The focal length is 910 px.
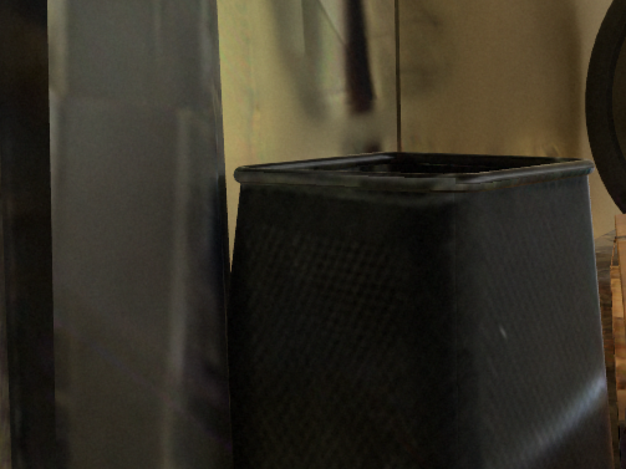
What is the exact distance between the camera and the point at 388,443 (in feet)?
1.354

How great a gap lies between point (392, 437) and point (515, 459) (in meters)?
0.060

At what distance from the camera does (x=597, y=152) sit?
4.719ft

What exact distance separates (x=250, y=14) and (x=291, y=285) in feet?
1.167

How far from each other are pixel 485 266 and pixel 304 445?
0.129 meters

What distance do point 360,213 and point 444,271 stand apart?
0.050 metres

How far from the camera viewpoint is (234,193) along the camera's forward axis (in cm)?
72.5

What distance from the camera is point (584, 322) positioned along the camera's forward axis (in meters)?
0.472

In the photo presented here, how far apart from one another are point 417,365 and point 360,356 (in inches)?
1.23

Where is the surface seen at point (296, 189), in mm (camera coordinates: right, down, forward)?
(-7, -22, 435)

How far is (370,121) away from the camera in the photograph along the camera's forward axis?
2.985ft

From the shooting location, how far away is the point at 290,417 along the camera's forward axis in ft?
1.474

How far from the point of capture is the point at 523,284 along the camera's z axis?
419mm

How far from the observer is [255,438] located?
0.465 metres

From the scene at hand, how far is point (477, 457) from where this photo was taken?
395 mm

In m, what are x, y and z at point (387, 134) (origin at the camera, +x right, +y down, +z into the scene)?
(0.079, -0.104, 0.943)

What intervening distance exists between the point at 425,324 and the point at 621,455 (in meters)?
0.214

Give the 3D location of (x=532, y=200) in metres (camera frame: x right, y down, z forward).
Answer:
(0.104, -0.016, 0.423)
